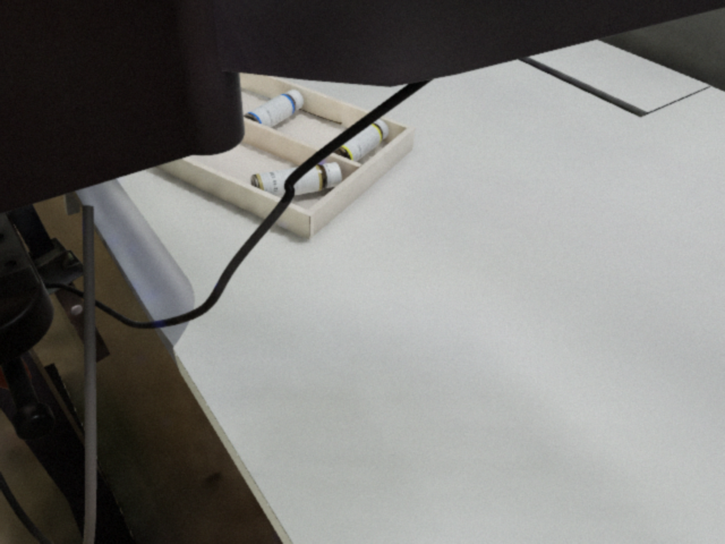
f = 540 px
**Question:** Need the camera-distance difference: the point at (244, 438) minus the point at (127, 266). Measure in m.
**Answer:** about -0.110m

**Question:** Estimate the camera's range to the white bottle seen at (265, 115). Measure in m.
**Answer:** about 0.548m

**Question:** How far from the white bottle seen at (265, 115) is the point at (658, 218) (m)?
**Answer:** about 0.392m

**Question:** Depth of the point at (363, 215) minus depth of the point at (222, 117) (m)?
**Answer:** about 0.286m

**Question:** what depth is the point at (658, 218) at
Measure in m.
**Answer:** about 0.501m

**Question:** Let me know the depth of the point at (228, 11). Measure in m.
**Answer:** about 0.165m

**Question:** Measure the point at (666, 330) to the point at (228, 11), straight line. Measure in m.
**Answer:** about 0.374m

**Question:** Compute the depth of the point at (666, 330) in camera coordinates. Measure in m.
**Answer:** about 0.398m

